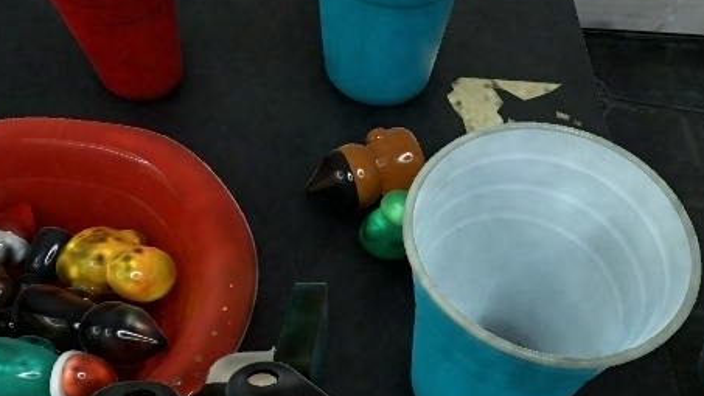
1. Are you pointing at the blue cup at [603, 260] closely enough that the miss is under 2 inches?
no
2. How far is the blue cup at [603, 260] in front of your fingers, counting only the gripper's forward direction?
roughly 3.9 inches
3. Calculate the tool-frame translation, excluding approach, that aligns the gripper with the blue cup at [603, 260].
right by 2.1 inches, then down by 1.2 inches
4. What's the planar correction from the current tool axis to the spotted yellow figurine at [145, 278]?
left by 5.2 inches, then down by 1.8 inches
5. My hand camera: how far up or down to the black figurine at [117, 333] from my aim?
down by 2.3 inches
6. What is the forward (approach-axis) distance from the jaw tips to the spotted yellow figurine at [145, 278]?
roughly 4.4 inches
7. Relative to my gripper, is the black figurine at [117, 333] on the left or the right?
left
